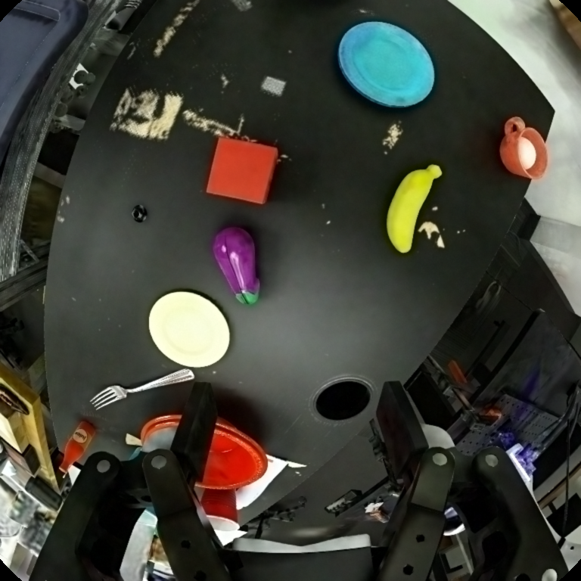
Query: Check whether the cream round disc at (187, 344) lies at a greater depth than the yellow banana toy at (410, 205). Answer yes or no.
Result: Yes.
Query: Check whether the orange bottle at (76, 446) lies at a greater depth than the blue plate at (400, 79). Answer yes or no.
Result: Yes.
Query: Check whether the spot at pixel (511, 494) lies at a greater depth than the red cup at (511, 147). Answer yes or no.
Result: No.
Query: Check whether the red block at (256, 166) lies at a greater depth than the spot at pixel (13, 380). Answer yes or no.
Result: No.
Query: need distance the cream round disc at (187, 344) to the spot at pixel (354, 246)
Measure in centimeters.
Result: ~21.2 cm.
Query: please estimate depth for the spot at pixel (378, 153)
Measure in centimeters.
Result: ~22.9 cm.
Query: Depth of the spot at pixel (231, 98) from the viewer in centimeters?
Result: ~20.6 cm.
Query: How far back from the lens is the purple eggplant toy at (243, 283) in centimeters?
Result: ~24.1 cm.
